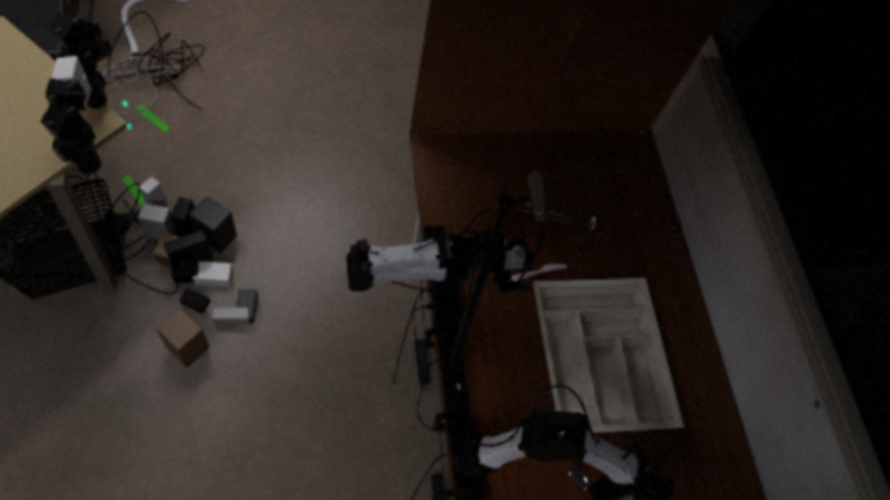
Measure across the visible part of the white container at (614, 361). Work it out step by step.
Physical size ~ 42.8 cm
Opposite edges: (594, 279), (621, 430)
Apparent size = sqrt((621 - 594)**2 + (430 - 279)**2) = 153 px
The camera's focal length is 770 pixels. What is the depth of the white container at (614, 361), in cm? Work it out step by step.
Distance = focal length * physical size / apparent size = 770 * 42.8 / 153 = 215.4 cm
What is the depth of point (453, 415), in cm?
197.3
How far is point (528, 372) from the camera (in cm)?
208.7
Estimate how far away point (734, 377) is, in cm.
209.1
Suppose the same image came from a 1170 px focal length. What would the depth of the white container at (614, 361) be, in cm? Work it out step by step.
Distance = focal length * physical size / apparent size = 1170 * 42.8 / 153 = 327.3 cm
